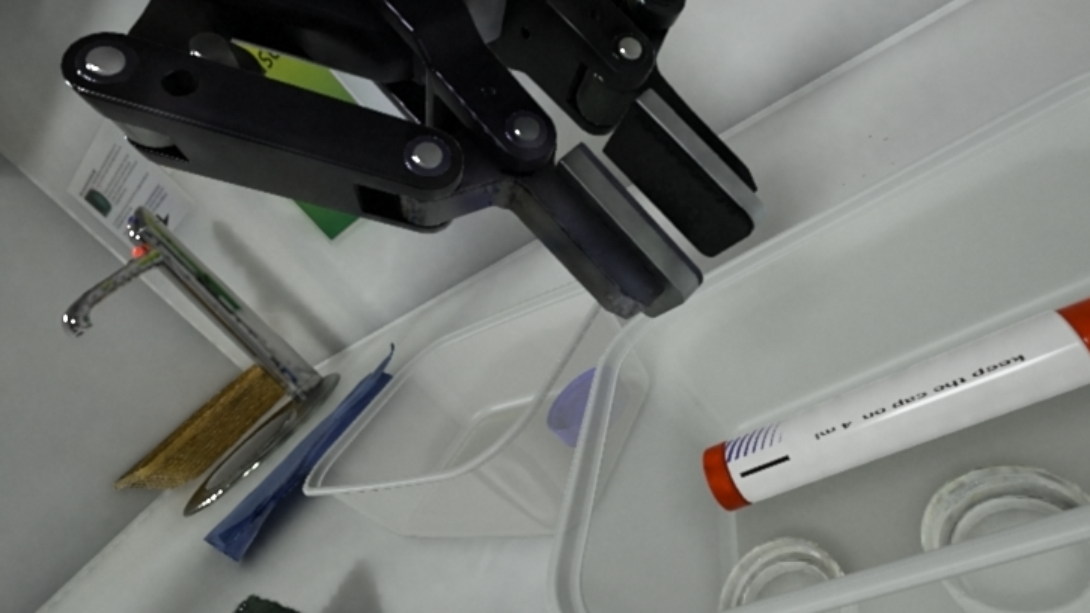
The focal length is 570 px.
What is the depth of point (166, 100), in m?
0.087
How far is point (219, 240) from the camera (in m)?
0.834
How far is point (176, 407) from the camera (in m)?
0.919
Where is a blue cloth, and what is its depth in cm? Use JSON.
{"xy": [235, 533], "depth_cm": 42.8}
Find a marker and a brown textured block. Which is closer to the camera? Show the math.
Marker: pixel (929, 393), depth ~ 14.2 cm
Brown textured block: pixel (219, 425), depth ~ 82.1 cm
Compare the depths: 14.2 < 82.1
Closer: marker
